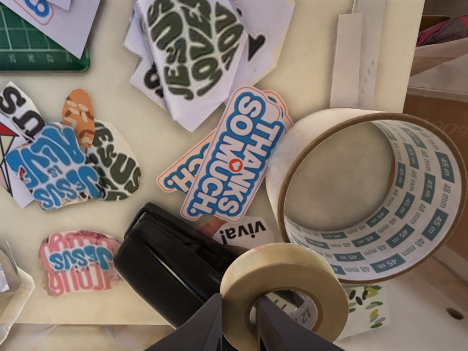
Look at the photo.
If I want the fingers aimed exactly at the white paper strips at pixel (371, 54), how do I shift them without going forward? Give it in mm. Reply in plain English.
Shift it 71 millimetres to the right and 108 millimetres up.
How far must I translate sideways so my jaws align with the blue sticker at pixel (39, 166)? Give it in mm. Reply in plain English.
My estimate is 118 millimetres to the left.
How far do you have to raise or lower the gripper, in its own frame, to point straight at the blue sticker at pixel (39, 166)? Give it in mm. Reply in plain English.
Looks like 48 millimetres up.
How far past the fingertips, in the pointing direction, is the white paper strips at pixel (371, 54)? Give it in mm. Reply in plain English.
Close to 53 millimetres.
